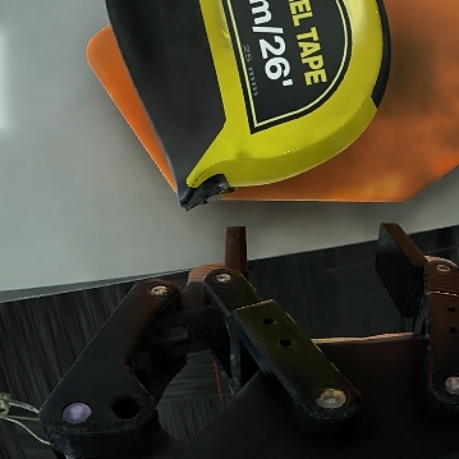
Which way is pixel x=110, y=33 from the fingertips, left or right, and how far (centimeters)? Round it. Don't use digits.
=> left: eight centimetres
Operator check: pixel x=428, y=82 left or right of TCP?
=> right
In the end effector frame, what up/down move lines me up with pixel x=110, y=33 (centimeters)? Round it. Don't use digits.
=> up: eight centimetres
